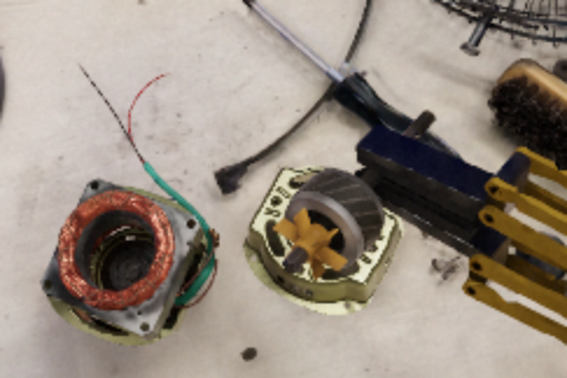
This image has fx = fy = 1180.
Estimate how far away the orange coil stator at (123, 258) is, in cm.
69.6
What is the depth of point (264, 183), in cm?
78.8
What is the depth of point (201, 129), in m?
0.815
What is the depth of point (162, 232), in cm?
68.2
